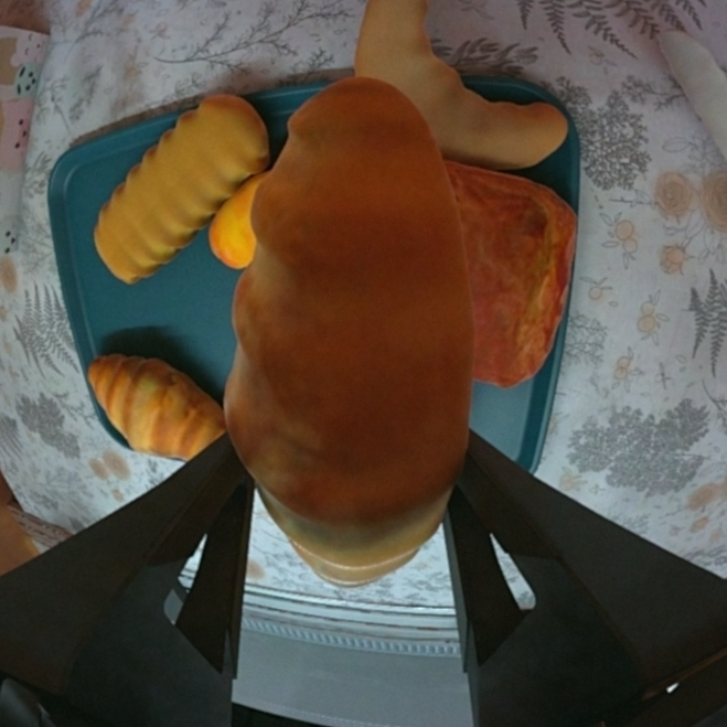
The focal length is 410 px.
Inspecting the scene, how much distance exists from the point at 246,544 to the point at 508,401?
0.675ft

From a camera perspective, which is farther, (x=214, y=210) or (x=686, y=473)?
(x=686, y=473)

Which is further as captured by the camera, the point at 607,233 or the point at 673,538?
the point at 673,538

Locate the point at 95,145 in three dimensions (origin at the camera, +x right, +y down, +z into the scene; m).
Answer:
(-0.192, -0.158, 0.219)

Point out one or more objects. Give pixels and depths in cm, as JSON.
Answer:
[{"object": "ridged bread roll", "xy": [213, 134], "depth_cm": 17.6}, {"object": "croissant", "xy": [134, 397], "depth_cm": 25.5}]

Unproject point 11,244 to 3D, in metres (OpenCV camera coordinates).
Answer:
(-0.338, -0.116, 0.277)

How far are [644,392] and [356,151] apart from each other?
264 millimetres

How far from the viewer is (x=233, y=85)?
0.670 feet

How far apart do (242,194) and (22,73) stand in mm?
269

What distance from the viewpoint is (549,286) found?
0.612 ft

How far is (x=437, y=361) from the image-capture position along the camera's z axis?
64 millimetres

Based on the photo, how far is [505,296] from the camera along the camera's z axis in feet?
0.599

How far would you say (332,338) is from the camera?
0.061 metres

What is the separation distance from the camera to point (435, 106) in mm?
154

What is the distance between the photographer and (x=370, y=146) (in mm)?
61

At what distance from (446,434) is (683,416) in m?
0.272

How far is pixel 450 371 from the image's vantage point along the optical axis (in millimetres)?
66

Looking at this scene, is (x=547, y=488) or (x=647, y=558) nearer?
(x=647, y=558)
